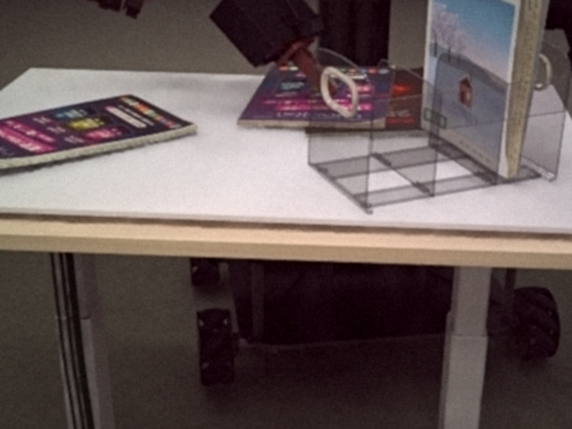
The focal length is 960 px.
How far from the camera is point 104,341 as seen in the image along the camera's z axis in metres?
1.39

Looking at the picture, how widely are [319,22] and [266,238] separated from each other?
371mm

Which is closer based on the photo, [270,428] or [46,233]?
[46,233]

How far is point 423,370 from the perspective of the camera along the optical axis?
1928 mm

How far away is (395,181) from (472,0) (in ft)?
0.71

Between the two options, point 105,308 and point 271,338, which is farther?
point 105,308

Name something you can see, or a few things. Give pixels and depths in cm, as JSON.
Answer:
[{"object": "purple magazine", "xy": [128, 115], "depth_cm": 122.9}]

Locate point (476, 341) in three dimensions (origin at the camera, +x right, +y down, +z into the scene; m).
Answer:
(0.255, 0.169, 1.270)

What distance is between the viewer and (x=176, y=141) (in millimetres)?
1168

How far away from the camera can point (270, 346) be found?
1766mm

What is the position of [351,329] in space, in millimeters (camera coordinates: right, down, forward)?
(124, 219, 1814)

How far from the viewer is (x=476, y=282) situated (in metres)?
1.24

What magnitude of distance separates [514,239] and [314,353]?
3.535 ft

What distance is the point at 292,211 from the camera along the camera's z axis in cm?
97.8

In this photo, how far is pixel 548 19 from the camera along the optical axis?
1734 millimetres

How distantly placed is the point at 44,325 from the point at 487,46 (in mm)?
1360

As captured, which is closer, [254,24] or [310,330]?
[254,24]

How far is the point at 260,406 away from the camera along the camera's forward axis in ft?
5.96
